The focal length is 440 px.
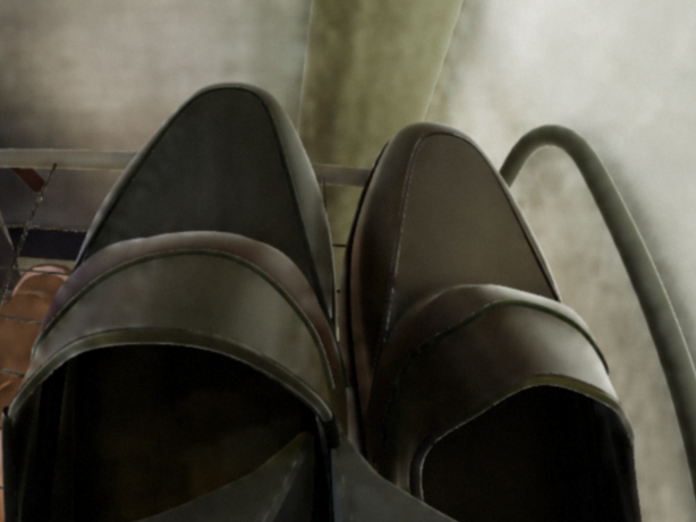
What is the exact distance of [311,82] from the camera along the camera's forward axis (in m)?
0.408

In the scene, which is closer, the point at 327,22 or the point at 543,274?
the point at 543,274

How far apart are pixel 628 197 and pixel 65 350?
22.7 centimetres

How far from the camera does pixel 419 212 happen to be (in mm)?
186

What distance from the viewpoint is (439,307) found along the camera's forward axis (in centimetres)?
12.7

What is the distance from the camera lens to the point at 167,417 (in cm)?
12.9

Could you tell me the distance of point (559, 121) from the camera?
24.1cm

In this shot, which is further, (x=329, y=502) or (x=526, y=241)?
(x=526, y=241)

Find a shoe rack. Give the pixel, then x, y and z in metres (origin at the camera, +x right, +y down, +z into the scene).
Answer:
[592, 164], at (0.118, -0.044, 0.186)

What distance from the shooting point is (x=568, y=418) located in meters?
0.160

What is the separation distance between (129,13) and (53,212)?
0.415 metres

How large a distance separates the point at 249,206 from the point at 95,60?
423 millimetres

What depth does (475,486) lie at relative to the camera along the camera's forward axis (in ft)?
0.483

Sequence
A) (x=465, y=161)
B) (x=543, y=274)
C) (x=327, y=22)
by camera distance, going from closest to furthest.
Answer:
(x=543, y=274) < (x=465, y=161) < (x=327, y=22)

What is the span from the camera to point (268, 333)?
0.245 ft

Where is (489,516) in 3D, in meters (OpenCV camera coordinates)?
(0.053, 0.097, 0.141)

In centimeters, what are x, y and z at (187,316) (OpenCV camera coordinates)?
(-2.4, 0.9, 6.4)

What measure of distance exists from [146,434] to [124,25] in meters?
0.444
